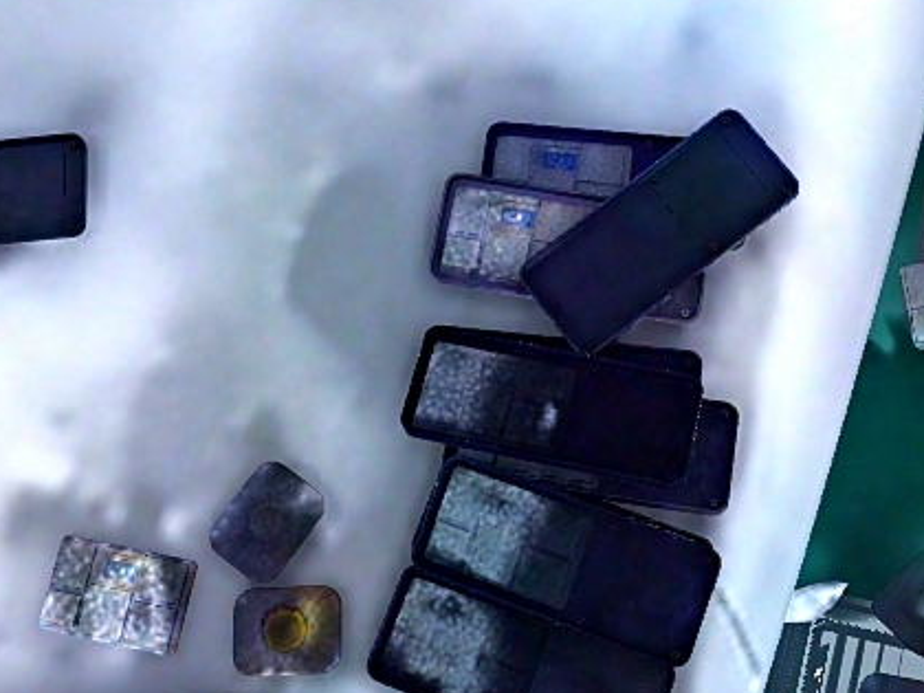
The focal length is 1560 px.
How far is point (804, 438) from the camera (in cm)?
69.4
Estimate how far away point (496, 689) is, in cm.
66.8
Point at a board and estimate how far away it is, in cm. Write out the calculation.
Location: (126, 588)
Edge pixels: (50, 580), (186, 609)
Size in pixels = sqrt((186 - 50)^2 + (609 - 580)^2) = 139 px
Real size ≈ 6.4 cm
Depth = focal length * real size / size in pixels = 1560 * 6.4 / 139 = 71.8 cm
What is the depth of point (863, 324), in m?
0.708
